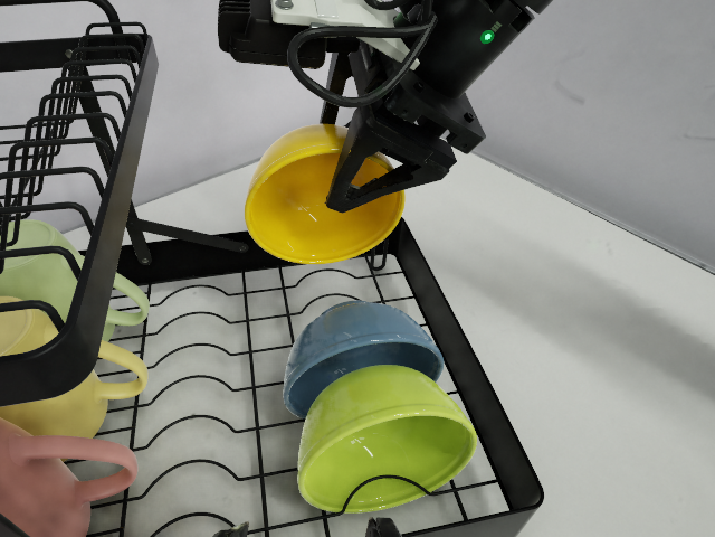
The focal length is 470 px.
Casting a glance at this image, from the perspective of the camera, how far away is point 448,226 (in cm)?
57.4

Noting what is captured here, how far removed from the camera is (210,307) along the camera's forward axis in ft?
1.512

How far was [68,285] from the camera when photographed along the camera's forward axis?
33.7cm

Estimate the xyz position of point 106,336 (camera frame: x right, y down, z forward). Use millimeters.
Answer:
(-211, 57, 385)

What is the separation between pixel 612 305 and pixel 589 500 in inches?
8.43

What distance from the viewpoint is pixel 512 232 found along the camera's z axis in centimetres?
57.1

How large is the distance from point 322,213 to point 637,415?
0.309 m

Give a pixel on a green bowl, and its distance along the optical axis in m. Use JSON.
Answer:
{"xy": [363, 436], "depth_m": 0.341}

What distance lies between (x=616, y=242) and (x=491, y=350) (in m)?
0.245

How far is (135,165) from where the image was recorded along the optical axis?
0.675 ft

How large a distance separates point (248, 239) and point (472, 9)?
0.283 metres

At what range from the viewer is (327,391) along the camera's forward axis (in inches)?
11.19

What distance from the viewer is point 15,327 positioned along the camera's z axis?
27.2cm

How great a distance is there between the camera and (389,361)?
1.262ft

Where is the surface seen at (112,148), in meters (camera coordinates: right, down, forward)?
(-0.185, -0.091, 0.345)

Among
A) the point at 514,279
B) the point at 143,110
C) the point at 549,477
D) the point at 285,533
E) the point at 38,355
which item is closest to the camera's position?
the point at 38,355

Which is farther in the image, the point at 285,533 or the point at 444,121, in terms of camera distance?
the point at 285,533

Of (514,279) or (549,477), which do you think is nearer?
(549,477)
